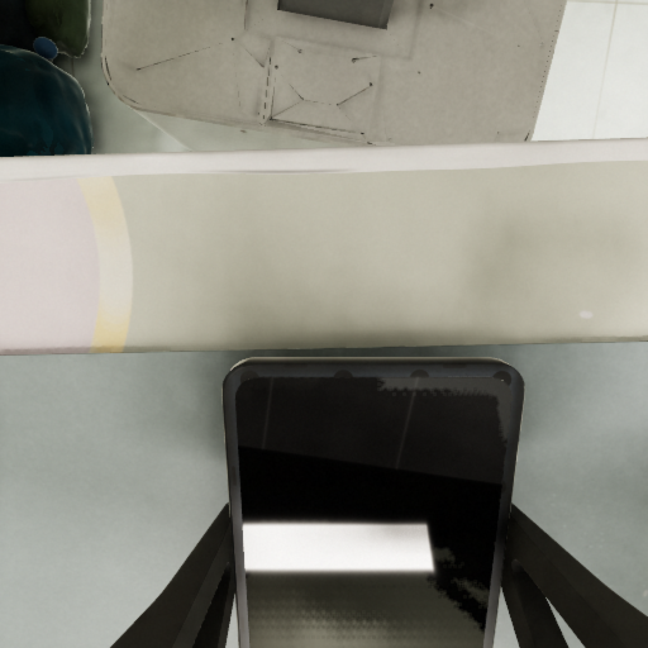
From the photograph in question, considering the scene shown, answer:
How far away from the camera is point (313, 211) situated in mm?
111

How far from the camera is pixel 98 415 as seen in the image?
0.398 feet

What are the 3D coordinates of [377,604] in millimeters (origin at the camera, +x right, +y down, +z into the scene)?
(15, 79, 104)

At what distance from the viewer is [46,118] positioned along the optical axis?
0.53 metres

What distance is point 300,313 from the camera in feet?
0.38

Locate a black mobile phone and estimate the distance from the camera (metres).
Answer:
[419, 539], 0.099 metres

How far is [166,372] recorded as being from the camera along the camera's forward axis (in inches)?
4.66

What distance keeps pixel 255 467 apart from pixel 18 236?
101 millimetres

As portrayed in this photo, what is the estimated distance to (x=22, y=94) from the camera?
0.51 metres

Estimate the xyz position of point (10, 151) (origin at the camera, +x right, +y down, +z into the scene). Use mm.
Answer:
(-454, -250, 532)

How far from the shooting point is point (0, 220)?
0.11m

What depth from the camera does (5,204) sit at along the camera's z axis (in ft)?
0.36

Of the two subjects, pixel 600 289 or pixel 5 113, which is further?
pixel 5 113

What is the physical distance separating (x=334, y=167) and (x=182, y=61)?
423 mm

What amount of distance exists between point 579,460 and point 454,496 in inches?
2.33

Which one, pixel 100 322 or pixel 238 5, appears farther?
pixel 238 5

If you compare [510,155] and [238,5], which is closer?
[510,155]

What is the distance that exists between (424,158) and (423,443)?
8.0 cm
